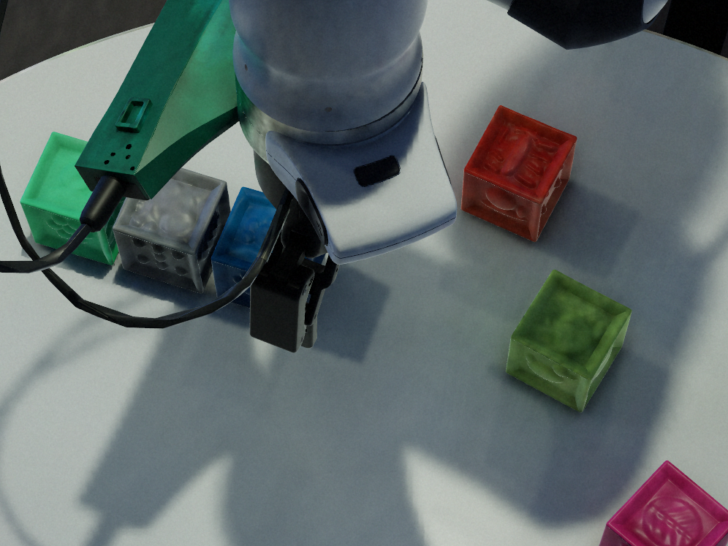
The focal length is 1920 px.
Input: So how far away from us is the red-orange building block at (502, 171) in this picture?
Output: 118.3 centimetres.
Input: Depth reading at the lime green building block at (560, 319)?
Output: 113.6 centimetres.
Input: Along the viewing direction, how far away is the point at (398, 101)?
Output: 87.7 centimetres.
Input: Would the point at (58, 522) be more than 200 centimetres from the camera in this shot? Yes or no?
Output: No.
Input: How far away does the pink building block at (685, 538) sit from the point where this was shot?
Output: 107.7 centimetres.
Input: Looking at this photo, what's the depth of the point at (77, 359)?
Output: 118.2 centimetres.
